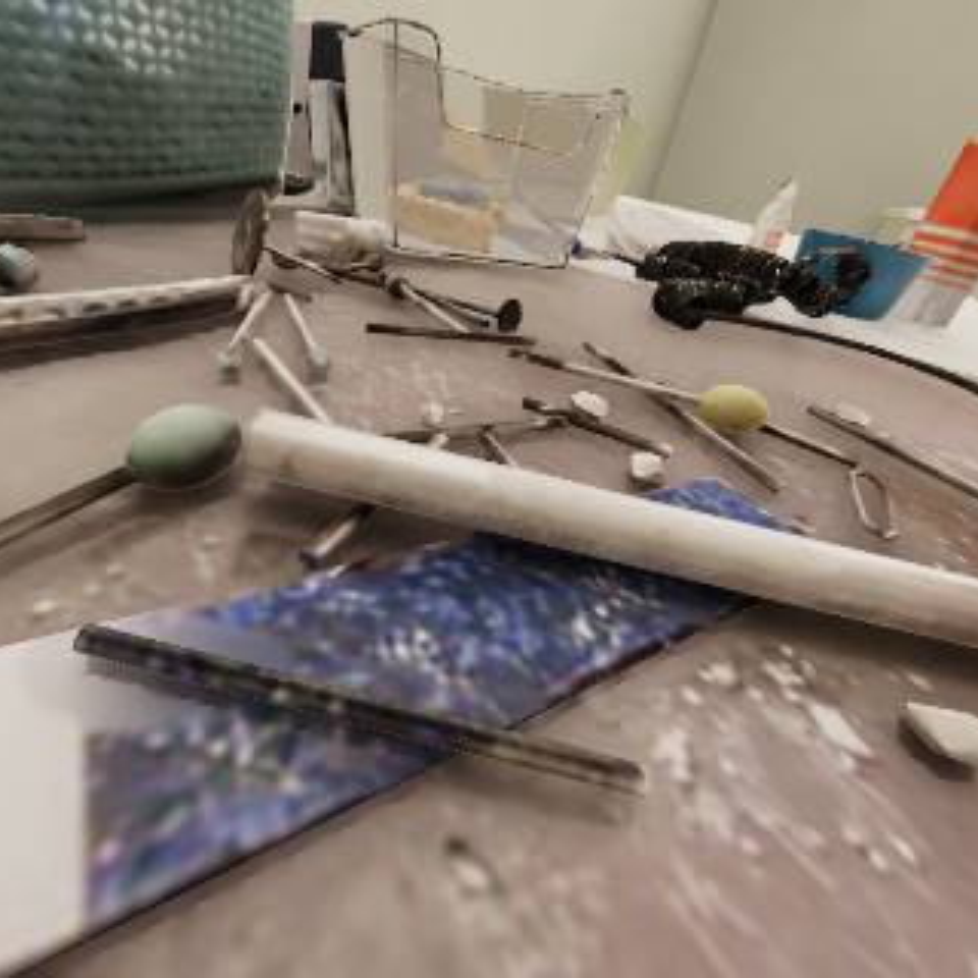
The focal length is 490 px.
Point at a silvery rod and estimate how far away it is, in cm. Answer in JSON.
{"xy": [304, 463], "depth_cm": 5.5}
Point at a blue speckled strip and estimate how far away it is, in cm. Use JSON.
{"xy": [80, 835], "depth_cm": 3.1}
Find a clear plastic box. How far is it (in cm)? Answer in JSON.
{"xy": [450, 194], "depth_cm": 17.8}
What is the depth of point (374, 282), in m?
0.14
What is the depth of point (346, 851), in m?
0.03
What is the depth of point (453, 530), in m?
0.06
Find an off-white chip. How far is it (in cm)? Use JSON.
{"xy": [948, 731], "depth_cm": 4.7}
